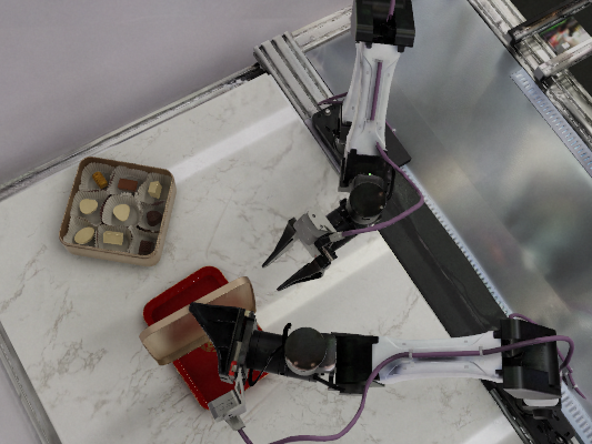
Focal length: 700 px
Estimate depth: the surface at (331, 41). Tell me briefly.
Around 1.57 meters.
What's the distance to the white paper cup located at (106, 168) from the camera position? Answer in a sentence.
I'd say 1.41 meters.
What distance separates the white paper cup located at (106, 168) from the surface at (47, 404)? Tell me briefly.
Around 0.46 meters.
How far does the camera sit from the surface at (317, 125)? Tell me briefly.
Roughly 1.47 meters.
